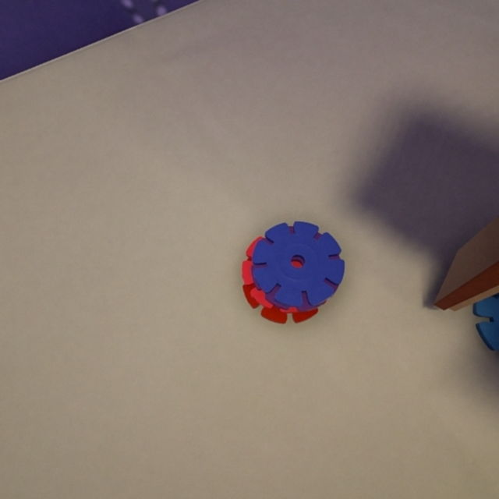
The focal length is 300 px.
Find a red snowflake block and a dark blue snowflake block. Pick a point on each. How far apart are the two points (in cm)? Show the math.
Red snowflake block: pixel (274, 317), depth ≈ 10.5 cm
Dark blue snowflake block: pixel (315, 270), depth ≈ 10.5 cm
Offset in the image plane ≈ 2.2 cm
Depth offset = 10.5 - 10.5 = 0.0 cm
Distance = √(offset in the image plane² + depth offset²) = √(2.2² + 0.0²) = 2.2 cm
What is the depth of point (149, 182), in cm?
13.5
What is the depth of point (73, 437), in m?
0.094
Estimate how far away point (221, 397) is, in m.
0.097
